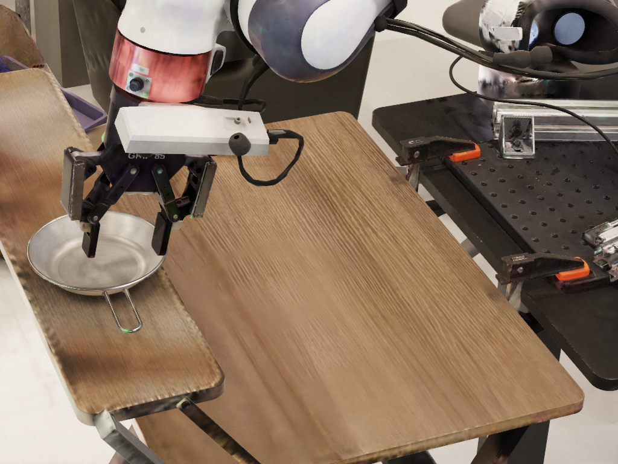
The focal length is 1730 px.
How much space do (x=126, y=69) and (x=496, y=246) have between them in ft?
2.066

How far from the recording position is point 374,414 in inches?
68.62

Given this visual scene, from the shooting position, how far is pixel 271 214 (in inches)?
80.33

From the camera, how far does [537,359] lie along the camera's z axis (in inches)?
71.98

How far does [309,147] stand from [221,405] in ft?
1.703

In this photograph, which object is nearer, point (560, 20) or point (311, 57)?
point (311, 57)

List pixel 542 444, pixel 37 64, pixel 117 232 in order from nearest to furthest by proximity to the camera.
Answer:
1. pixel 117 232
2. pixel 542 444
3. pixel 37 64

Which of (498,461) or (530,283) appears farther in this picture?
(530,283)

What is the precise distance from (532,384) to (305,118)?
584 mm

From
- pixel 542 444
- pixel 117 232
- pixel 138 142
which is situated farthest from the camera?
pixel 542 444

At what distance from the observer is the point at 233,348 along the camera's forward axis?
182.2 cm

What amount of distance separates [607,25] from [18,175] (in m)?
0.806

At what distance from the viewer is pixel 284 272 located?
194.3 centimetres

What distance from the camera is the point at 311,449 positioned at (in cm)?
169.4

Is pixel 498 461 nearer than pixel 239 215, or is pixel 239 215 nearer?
pixel 498 461

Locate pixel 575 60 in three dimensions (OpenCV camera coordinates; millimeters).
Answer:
(343, -220, 2222)

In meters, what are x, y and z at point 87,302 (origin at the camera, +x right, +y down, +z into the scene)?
(-0.214, 0.068, 1.665)

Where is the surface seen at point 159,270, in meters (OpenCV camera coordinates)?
(-0.149, 0.039, 1.712)

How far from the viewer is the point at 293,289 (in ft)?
6.284

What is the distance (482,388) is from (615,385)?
0.142m

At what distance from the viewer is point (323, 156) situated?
7.068 feet

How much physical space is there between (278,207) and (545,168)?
0.336m

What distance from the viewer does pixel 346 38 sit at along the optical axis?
1470 millimetres
